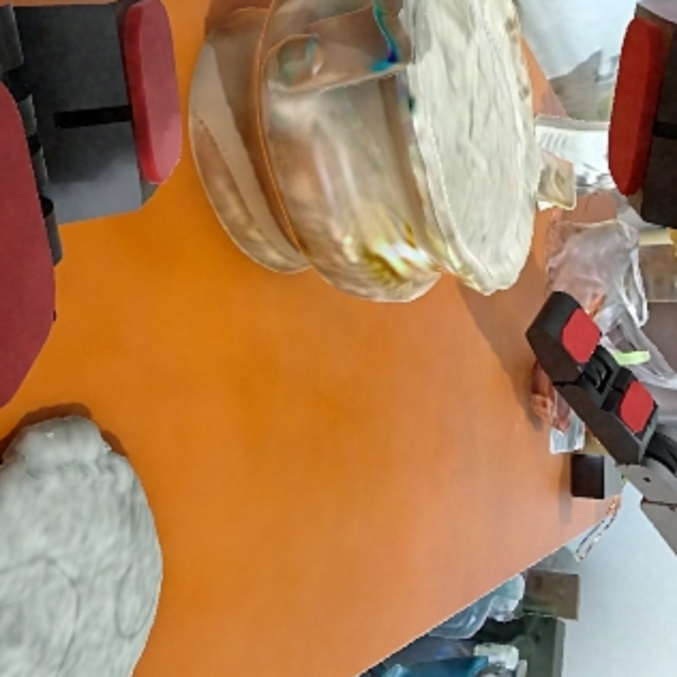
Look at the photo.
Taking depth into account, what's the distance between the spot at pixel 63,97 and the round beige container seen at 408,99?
13.8 cm
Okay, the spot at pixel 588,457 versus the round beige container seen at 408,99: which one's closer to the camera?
The round beige container seen at 408,99
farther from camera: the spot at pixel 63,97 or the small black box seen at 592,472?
The small black box seen at 592,472
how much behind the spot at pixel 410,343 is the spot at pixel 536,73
31.1 cm
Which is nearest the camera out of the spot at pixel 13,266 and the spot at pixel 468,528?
The spot at pixel 13,266
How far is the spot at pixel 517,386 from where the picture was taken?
70.8 cm
